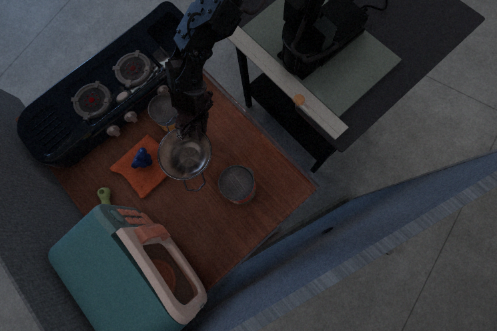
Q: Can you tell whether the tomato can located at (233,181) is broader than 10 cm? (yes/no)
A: no
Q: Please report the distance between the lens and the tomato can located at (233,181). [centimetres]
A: about 46.3 cm
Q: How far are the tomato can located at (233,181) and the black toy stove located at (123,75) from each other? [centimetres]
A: about 35.1 cm
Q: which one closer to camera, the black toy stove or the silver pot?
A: the silver pot
